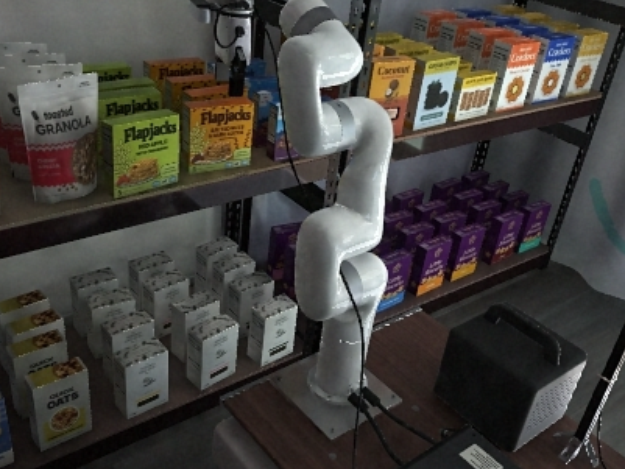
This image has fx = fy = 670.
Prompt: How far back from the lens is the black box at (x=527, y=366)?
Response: 4.2 feet

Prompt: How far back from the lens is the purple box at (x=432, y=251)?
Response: 7.4 feet

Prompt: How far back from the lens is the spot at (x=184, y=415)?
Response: 5.9 feet

